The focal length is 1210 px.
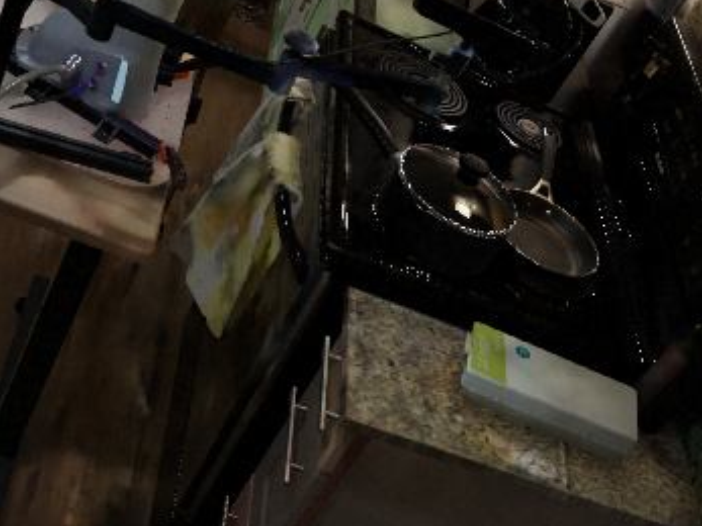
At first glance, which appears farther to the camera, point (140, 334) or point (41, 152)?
point (140, 334)

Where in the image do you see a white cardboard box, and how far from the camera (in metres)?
[496,361], 1.766 metres

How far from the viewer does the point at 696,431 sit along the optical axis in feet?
6.26

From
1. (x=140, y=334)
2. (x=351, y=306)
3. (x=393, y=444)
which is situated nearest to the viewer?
(x=393, y=444)

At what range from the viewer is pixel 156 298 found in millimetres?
2961

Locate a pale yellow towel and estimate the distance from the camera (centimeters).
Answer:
(235, 233), 207.2 centimeters

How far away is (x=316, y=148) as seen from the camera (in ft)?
6.95

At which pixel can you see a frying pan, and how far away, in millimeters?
(555, 235), 2095 millimeters

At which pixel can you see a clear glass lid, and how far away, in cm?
(450, 195), 182.2 cm

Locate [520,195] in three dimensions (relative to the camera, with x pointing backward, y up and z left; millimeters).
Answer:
(-2088, 117, -294)

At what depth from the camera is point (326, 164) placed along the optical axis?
80.45 inches

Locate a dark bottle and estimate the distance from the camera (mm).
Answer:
(682, 387), 1841 mm

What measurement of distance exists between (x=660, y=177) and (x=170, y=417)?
3.747ft

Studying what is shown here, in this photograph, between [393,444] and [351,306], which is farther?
[351,306]

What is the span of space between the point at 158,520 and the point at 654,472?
97.1cm

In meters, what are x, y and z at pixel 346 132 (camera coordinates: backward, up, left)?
(-2.066, 0.219, 0.005)

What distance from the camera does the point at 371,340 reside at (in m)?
1.78

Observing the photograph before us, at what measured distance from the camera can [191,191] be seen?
3342mm

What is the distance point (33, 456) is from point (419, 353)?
101.1cm

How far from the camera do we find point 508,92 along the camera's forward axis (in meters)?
2.49

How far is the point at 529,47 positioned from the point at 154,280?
1632 millimetres

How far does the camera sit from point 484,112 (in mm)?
2373
